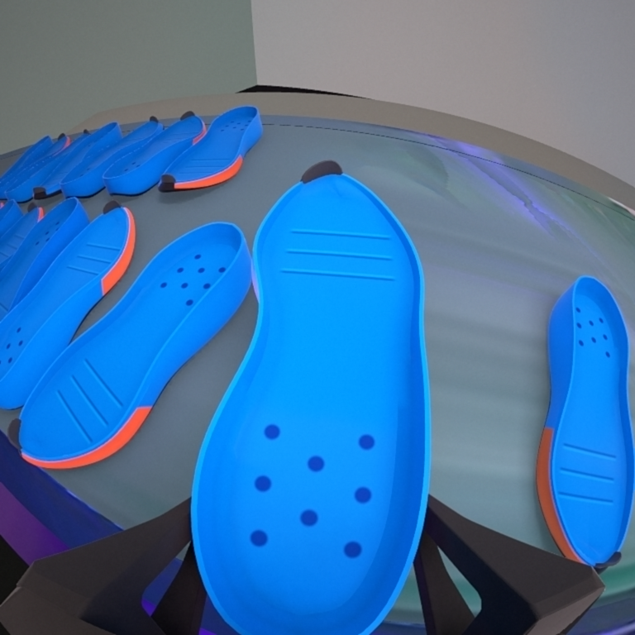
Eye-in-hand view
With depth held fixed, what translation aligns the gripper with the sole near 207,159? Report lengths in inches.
5.6 inches to the left / 8.3 inches up
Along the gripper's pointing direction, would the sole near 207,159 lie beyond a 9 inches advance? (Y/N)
Y
